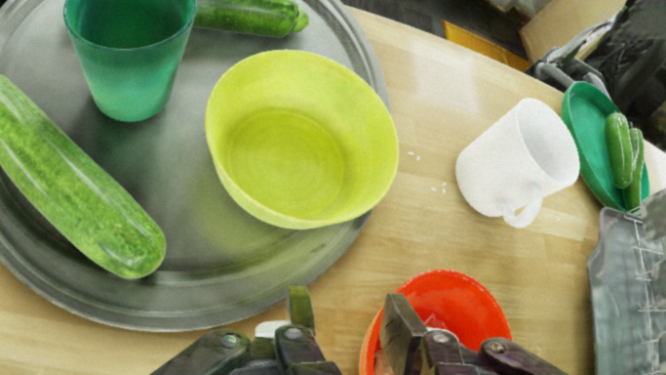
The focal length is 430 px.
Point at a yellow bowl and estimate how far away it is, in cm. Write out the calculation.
Position in the image: (343, 151)
Edges: (273, 50), (330, 224)
Span in the image = sqrt((330 - 273)^2 + (224 - 50)^2) = 183 px
Physical span: about 11.9 cm
Depth = focal length * physical span / span in the image = 430 * 11.9 / 183 = 28.0 cm
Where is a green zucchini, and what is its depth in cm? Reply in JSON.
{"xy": [109, 232], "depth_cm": 20.3}
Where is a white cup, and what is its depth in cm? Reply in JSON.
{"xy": [503, 180], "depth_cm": 28.3}
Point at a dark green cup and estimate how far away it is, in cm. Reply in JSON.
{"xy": [127, 77], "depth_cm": 21.1}
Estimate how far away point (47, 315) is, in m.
0.219
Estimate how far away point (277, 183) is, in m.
0.279
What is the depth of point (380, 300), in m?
0.282
